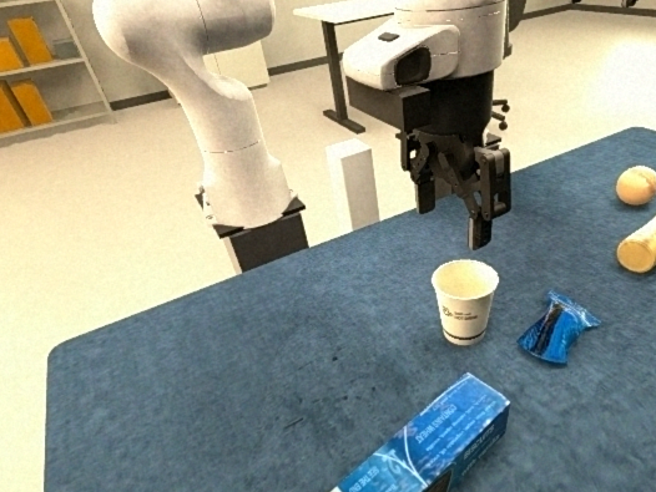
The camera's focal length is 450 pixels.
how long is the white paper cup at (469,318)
4.1 in
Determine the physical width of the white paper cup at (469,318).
2.4 in
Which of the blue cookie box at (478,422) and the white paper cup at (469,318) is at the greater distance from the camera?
the white paper cup
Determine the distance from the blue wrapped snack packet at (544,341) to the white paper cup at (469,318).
3.7 in
